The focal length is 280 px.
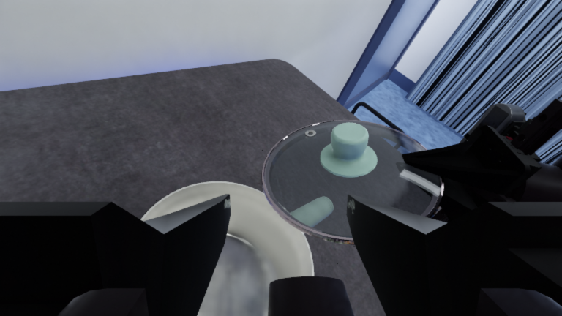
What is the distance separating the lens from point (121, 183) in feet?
1.347

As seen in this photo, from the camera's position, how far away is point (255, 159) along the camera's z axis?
0.538 meters

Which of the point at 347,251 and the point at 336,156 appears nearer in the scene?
the point at 336,156

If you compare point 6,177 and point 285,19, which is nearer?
point 6,177

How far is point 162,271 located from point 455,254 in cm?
6.9

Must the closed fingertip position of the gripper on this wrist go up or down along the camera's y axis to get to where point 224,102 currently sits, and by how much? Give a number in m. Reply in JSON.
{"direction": "up", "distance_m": 0.145}

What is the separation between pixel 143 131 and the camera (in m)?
0.493

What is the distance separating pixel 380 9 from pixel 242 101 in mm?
815

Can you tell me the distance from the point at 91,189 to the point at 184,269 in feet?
1.265

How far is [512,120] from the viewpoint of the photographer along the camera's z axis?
287 millimetres

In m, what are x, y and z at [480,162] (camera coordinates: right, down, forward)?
(0.178, 0.004, 0.253)

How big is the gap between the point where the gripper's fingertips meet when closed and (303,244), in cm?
16.4

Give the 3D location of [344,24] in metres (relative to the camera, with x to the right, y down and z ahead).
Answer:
(0.227, -0.479, 1.018)

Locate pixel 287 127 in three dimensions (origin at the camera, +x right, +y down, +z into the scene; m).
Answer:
(0.014, -0.069, 0.642)

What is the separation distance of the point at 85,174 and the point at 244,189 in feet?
0.853

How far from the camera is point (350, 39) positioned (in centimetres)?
112.0

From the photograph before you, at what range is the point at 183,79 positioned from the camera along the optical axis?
0.637m

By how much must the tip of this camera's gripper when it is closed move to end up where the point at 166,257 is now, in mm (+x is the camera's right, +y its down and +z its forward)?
(-33, 3, -57)

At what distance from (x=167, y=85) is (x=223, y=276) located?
1.458 ft

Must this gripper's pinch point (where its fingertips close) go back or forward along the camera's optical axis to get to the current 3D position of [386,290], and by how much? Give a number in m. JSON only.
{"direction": "back", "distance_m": 0.037}

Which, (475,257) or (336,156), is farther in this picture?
(336,156)

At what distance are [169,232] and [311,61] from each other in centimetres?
104.4

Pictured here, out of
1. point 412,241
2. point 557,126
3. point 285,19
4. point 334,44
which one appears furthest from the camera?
point 334,44

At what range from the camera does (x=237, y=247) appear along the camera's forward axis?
336 mm

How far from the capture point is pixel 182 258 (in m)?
0.081

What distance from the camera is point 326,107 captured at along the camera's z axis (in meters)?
0.768

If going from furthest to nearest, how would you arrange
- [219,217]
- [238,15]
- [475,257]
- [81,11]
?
[238,15] → [81,11] → [219,217] → [475,257]
